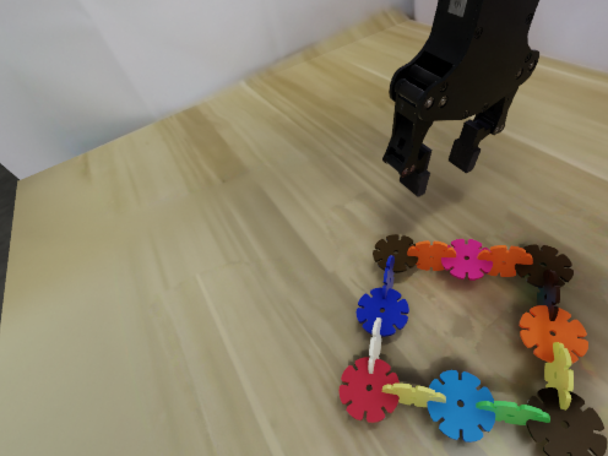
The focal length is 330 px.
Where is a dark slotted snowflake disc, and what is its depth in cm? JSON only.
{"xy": [549, 294], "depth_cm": 18.4}
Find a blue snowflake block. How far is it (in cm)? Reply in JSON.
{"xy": [450, 417], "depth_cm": 15.9}
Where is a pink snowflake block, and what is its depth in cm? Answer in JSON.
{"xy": [473, 251], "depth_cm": 21.6}
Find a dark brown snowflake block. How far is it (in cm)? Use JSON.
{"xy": [584, 425], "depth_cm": 14.9}
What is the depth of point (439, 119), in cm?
17.0
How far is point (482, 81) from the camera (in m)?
0.170
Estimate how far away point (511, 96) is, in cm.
20.2
